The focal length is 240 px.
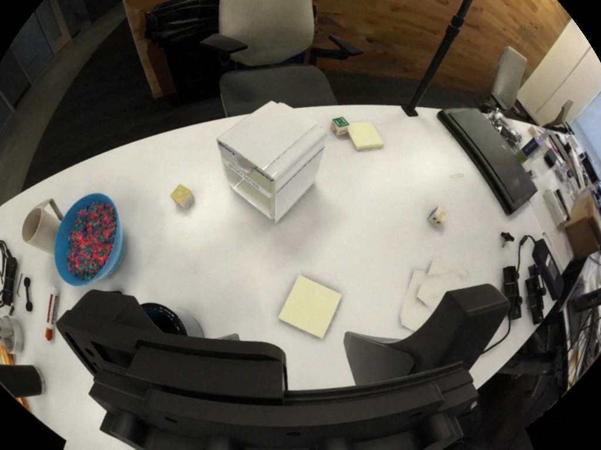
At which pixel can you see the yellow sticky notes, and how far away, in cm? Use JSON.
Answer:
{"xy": [306, 304], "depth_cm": 35.1}

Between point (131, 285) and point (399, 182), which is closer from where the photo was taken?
point (131, 285)

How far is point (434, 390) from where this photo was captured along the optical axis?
27 millimetres

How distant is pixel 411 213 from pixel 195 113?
1.71m

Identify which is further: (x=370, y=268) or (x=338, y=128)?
(x=338, y=128)

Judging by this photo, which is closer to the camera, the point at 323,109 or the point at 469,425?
the point at 323,109

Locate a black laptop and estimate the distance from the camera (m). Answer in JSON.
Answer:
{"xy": [480, 145], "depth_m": 0.554}

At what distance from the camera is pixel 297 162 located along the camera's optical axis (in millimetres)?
306

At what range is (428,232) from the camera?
17.34 inches

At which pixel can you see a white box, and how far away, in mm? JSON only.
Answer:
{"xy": [270, 149], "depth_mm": 300}

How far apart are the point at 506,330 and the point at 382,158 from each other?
1.708 ft

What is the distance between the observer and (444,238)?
1.443 feet

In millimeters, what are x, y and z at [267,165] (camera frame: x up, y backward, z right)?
(75, -288, -42)

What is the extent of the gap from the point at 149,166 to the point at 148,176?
28 mm

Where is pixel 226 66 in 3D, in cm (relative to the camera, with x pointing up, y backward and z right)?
(84.4, -101.2, -39.1)

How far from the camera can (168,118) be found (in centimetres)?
150.1

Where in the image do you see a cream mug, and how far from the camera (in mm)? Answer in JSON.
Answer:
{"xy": [44, 237], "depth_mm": 262}

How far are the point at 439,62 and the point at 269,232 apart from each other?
0.59 metres

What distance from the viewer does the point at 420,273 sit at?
1.307 ft

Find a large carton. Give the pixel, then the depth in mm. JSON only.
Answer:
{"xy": [566, 229], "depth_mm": 531}

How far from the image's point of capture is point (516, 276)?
0.38 m

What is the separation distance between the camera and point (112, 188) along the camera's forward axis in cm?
40.1
